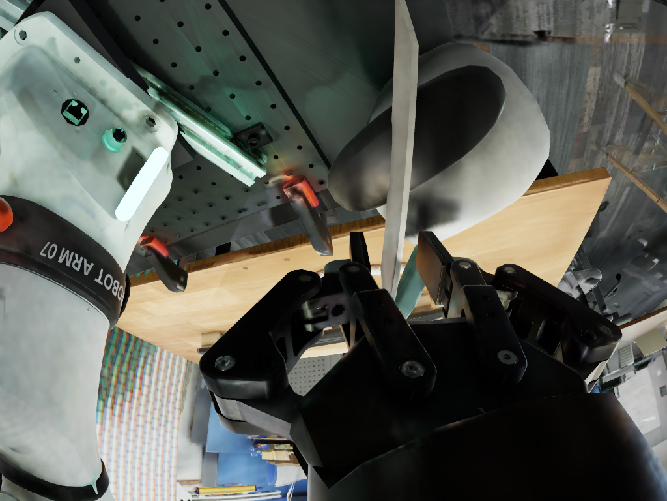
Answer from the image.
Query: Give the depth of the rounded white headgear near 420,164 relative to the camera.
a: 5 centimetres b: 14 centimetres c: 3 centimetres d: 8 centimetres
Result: b
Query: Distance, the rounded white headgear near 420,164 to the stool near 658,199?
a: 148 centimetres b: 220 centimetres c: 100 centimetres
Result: a
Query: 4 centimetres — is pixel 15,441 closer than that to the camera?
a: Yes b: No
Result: b
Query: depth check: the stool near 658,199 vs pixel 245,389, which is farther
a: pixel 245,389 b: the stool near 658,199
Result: b
